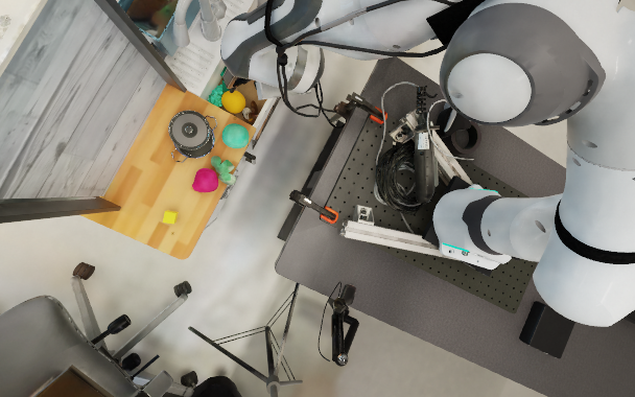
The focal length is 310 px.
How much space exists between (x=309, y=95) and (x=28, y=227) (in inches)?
50.08

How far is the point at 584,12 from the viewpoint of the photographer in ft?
0.762

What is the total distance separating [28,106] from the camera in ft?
1.409

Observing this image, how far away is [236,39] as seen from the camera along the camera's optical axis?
48.6 centimetres

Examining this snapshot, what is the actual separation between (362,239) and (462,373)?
142.5 centimetres

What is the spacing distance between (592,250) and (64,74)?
29.12 inches

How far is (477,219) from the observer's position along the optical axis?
2.003 ft

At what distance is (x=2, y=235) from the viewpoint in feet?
3.999

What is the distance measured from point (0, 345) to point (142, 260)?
544 millimetres

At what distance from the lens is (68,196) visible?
0.650 metres

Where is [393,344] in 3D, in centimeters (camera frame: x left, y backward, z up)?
(-37.9, -157.4, -73.1)

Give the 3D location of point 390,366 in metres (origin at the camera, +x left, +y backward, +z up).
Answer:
(-0.363, -1.575, -0.841)

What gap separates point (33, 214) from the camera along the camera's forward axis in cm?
49.0

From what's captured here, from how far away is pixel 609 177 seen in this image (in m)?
0.303

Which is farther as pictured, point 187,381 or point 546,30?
point 187,381

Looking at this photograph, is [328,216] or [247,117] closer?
[328,216]

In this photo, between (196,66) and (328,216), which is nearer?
(328,216)
